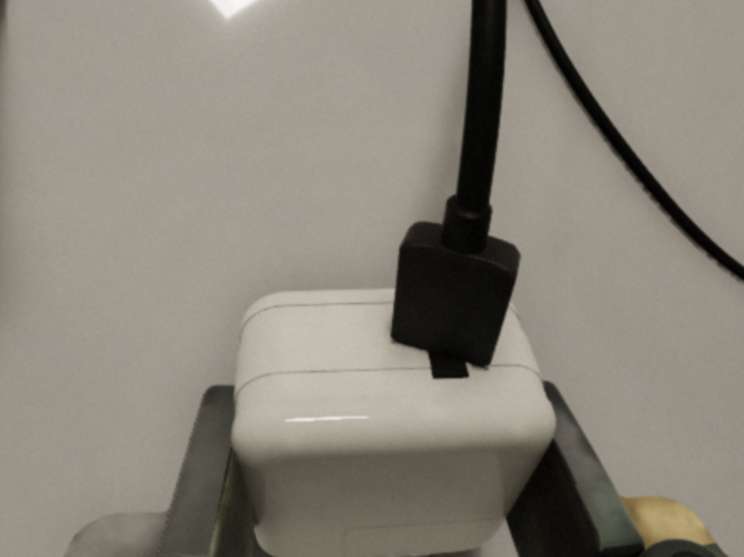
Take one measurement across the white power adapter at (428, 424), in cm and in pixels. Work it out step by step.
Physical size ≈ 4.2 cm
Opposite edges: (232, 424), (556, 424)
Size in the image = 556 − 232 = 324 px
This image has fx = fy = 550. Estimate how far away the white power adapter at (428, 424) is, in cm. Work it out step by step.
Depth = focal length × physical size ÷ size in the image = 550 × 4.2 ÷ 324 = 7.1 cm
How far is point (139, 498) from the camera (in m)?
0.120
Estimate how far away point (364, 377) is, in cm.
7.0
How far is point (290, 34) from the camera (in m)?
0.112
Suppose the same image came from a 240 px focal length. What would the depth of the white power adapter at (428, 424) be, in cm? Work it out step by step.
Depth = focal length × physical size ÷ size in the image = 240 × 4.2 ÷ 324 = 3.1 cm
